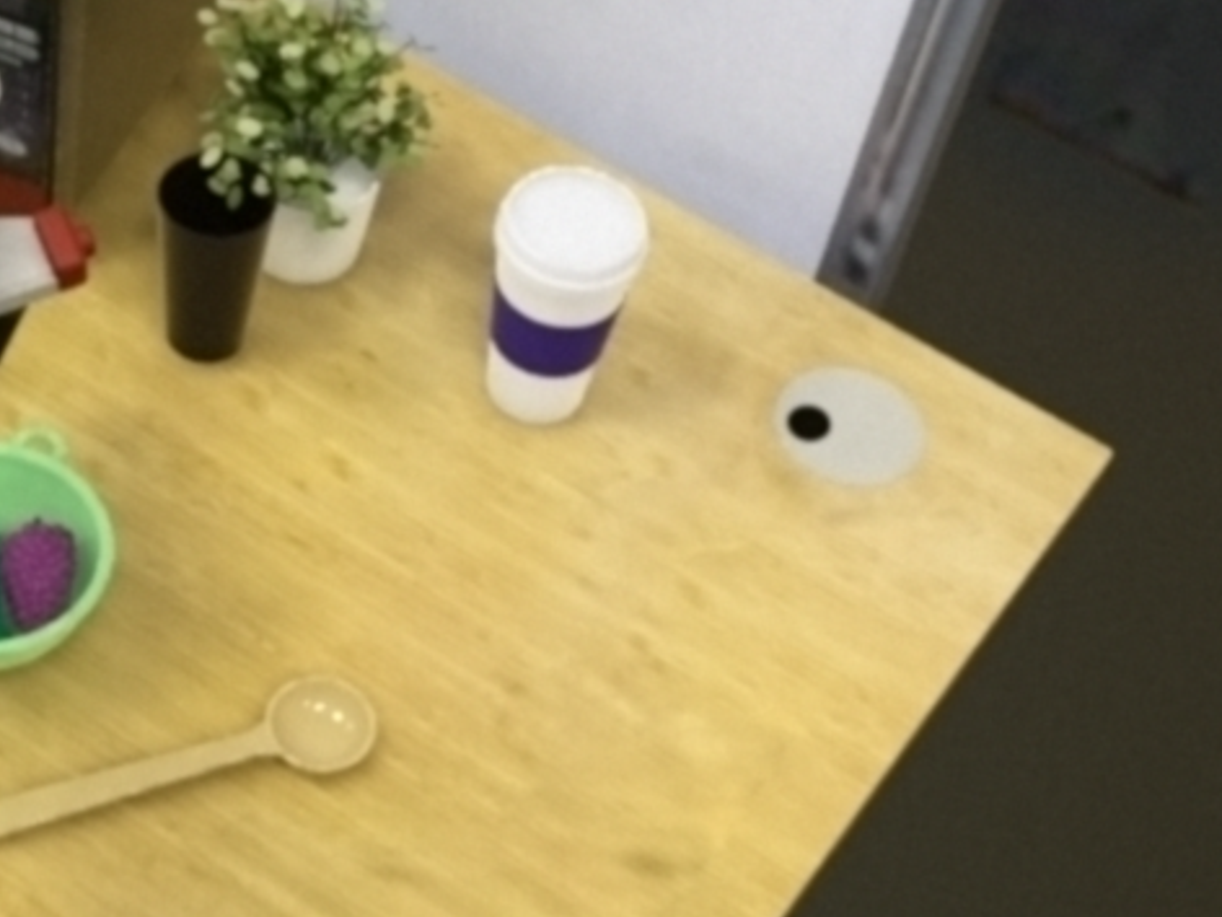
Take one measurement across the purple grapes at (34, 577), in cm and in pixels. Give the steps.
Actual size ≈ 4.7 cm
Endpoints: (0, 577), (75, 577)
Apparent size = 75 - 0 = 75 px
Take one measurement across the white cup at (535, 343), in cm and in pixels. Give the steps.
Actual size ≈ 7.2 cm
Endpoints: (489, 332), (597, 358)
Apparent size = √((597 - 489)² + (358 - 332)²) = 111 px
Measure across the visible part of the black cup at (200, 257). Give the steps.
Actual size ≈ 6.6 cm
Endpoints: (160, 257), (263, 257)
Apparent size = 263 - 160 = 103 px
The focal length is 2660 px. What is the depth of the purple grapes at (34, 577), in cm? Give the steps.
Depth = focal length × actual size / apparent size = 2660 × 4.7 / 75 = 166.7 cm
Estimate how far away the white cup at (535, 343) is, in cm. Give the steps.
Depth = focal length × actual size / apparent size = 2660 × 7.2 / 111 = 172.5 cm
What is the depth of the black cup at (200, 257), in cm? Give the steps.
Depth = focal length × actual size / apparent size = 2660 × 6.6 / 103 = 170.4 cm
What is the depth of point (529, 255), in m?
1.634
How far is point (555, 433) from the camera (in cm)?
176.3
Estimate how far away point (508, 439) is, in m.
1.757
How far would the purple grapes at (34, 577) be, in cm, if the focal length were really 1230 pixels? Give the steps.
Depth = focal length × actual size / apparent size = 1230 × 4.7 / 75 = 77.1 cm
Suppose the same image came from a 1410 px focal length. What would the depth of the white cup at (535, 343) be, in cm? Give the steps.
Depth = focal length × actual size / apparent size = 1410 × 7.2 / 111 = 91.5 cm
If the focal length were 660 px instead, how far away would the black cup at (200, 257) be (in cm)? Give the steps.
Depth = focal length × actual size / apparent size = 660 × 6.6 / 103 = 42.3 cm
